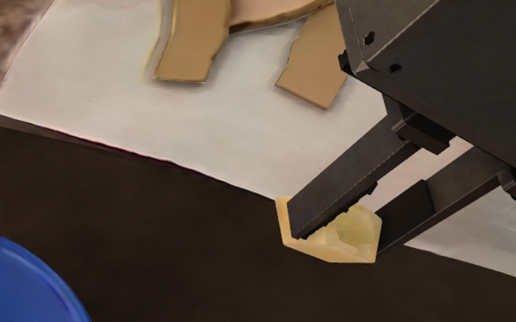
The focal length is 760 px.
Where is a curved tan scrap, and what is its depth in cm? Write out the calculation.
Pixel: (188, 33)
Endpoints: (170, 33), (222, 47)
Span in the image = sqrt((222 - 170)**2 + (47 - 33)**2) = 54 px
True span ~ 3.7 cm
Depth = focal length * true span / span in the image = 760 * 3.7 / 54 = 52.1 cm
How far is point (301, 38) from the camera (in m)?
0.513
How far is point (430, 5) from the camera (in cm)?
23.3
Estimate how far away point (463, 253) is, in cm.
44.3
